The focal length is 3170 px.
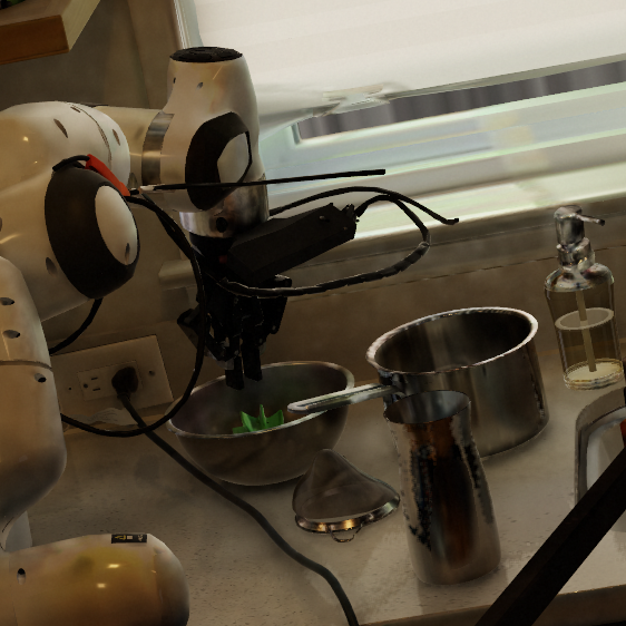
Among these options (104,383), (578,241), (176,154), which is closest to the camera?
(176,154)

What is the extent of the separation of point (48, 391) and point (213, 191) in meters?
0.505

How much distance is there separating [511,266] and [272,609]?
616 mm

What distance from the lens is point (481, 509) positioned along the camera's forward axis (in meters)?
2.862

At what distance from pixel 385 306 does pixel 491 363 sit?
30.7 cm

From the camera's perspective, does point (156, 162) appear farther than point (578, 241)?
No

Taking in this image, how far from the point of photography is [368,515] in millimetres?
3053

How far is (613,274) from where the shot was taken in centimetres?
336.5

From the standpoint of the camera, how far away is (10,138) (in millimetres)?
2638

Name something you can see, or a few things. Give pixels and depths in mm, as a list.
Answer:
- steel pot (479,358): 3268 mm
- tall metal cup (419,430): 2826 mm
- clear soap pump bottle (584,310): 3226 mm
- small metal strainer (340,492): 3050 mm
- dark cord (314,566): 2921 mm

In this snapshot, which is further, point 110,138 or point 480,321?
point 480,321

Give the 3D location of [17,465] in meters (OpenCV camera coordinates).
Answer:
(-0.228, 0.117, 2.444)

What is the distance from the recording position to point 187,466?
3234mm

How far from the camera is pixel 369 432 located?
328.5 centimetres

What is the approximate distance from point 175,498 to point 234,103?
451mm

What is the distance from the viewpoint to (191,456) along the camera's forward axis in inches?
125.88

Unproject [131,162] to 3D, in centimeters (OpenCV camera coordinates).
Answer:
(-16.8, -14.0, 294.7)

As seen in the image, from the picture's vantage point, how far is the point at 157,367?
135.42 inches
